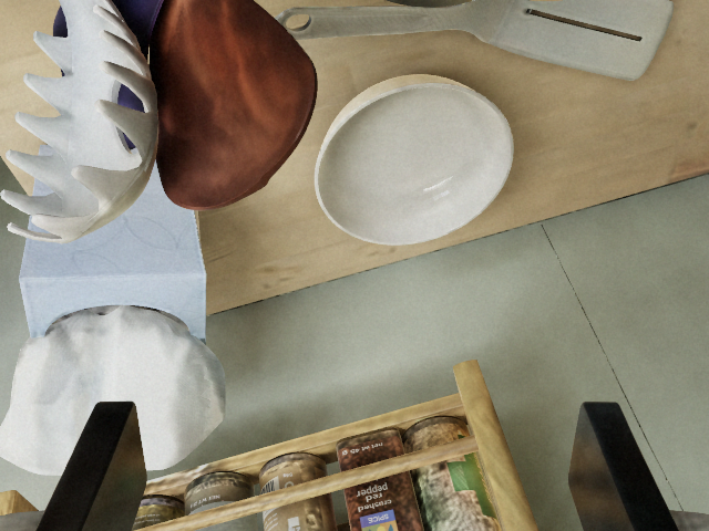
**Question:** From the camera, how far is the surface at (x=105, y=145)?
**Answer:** about 26.3cm

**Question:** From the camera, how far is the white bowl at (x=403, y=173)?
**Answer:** about 61.8cm

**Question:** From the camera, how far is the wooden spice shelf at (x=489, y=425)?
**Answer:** about 46.4cm

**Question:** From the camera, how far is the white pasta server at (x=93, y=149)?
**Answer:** about 26.3cm

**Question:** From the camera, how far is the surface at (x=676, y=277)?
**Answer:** about 62.8cm

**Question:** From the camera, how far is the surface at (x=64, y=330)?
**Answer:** about 50.7cm

